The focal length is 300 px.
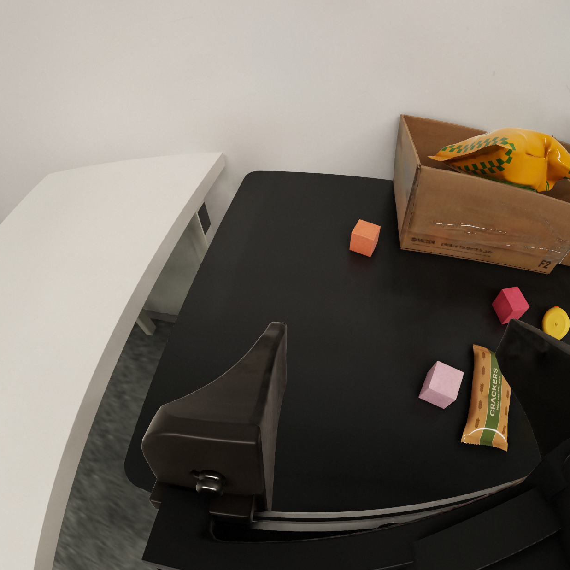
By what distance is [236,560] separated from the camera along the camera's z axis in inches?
1.38

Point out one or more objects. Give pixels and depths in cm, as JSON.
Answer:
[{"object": "orange cube block", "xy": [363, 235], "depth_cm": 41.5}, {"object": "light pink cube block", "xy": [438, 379], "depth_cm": 27.8}, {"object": "bright pink cube block", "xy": [514, 307], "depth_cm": 32.1}, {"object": "yellow rubber duck", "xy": [555, 329], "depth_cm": 30.5}, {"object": "brown snack packet", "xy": [489, 422], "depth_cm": 25.2}]

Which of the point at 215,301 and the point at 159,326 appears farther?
the point at 159,326

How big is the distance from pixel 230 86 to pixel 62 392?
557mm

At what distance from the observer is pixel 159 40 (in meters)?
0.40

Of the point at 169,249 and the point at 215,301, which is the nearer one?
the point at 215,301

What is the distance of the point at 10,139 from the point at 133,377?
3.363ft

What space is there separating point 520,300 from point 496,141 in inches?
8.38

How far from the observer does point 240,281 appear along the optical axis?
422mm

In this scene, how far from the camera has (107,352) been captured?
309 mm

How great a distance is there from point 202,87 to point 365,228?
1.330 ft

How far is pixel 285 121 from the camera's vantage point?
1.688 feet

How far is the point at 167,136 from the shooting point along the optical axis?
0.57 meters

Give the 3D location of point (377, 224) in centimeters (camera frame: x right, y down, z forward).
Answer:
(15.4, -10.2, 48.2)

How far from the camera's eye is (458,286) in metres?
0.39

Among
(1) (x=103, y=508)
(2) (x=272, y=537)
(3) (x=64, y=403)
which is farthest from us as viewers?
(1) (x=103, y=508)

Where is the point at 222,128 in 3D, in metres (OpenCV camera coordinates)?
(-0.126, -0.317, 0.545)

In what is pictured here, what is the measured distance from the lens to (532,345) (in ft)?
0.30
